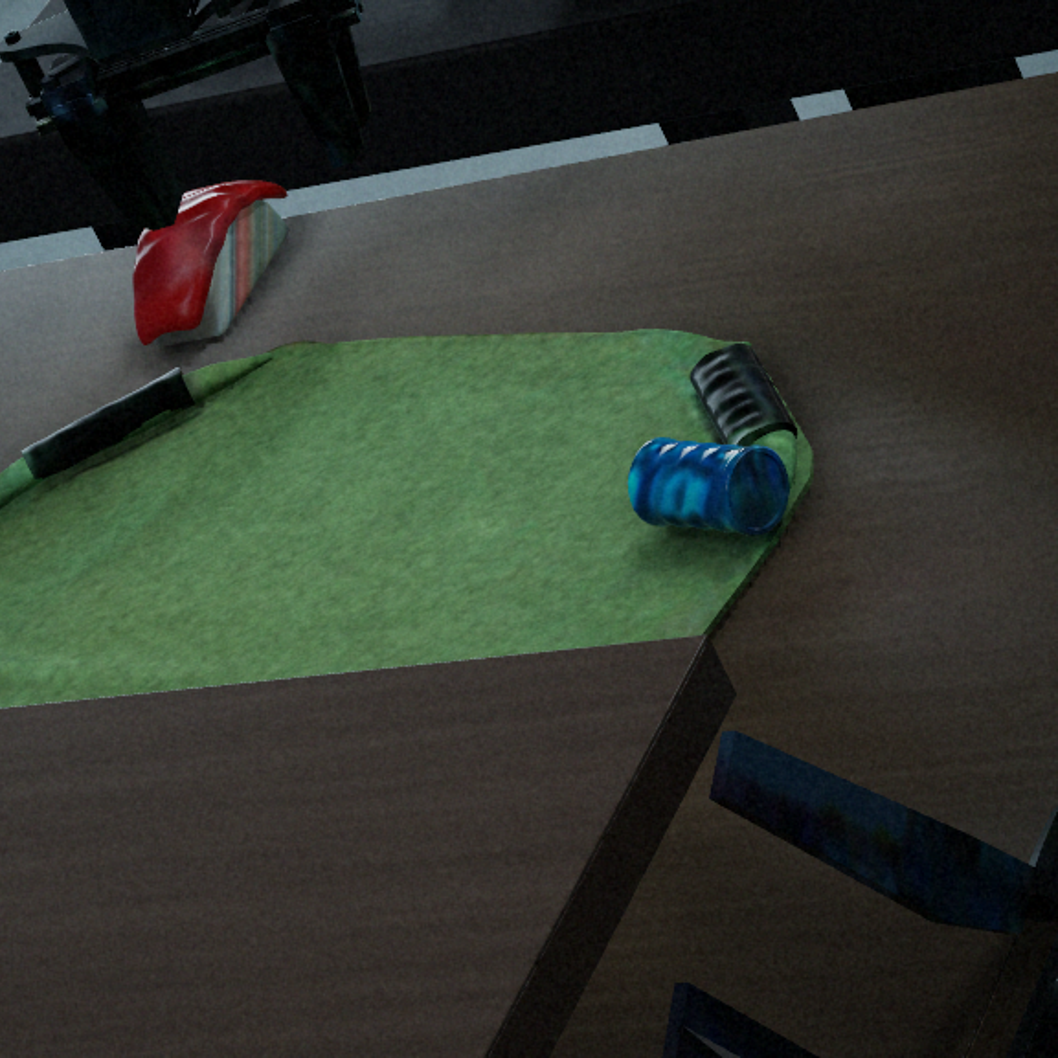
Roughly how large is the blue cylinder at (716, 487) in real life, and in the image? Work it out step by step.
Actual size ≈ 4.1 cm
Edge pixels: (628, 480), (789, 493)
Apparent size = √((789 − 628)² + (493 − 480)²) = 162 px
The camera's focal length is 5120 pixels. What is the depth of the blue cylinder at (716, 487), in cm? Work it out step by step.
Depth = focal length × actual size ÷ apparent size = 5120 × 4.1 ÷ 162 = 129.6 cm
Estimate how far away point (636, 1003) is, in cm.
112.6
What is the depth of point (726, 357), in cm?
132.7
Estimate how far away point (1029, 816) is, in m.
1.12
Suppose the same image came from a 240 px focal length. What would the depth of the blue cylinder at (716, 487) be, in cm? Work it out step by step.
Depth = focal length × actual size ÷ apparent size = 240 × 4.1 ÷ 162 = 6.1 cm
